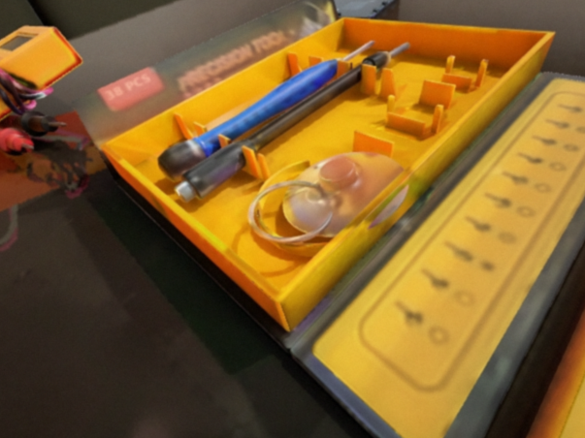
Seen from the camera, which is farther off, pixel (61,102) or the clear suction cup located at (323,187)?
pixel (61,102)
depth of pixel (65,162)
[metres]
roughly 0.151 m
I'd like the distance from the camera to the black flexible extension shaft located at (226,165). [metres]
roughly 0.102 m
Find the real distance, not the image one, between the clear suction cup located at (323,187) and the black flexible extension shaft located at (226,165). [metres]
roughly 0.036 m
Estimate the true distance between pixel (61,102) and pixel (65,162). [metres]
roughly 0.092 m
What's the camera's distance to pixel (295,209), in metres?
roughly 0.086 m
What depth would a depth sensor at the camera report for pixel (353,18), in metres?
roughly 0.170 m
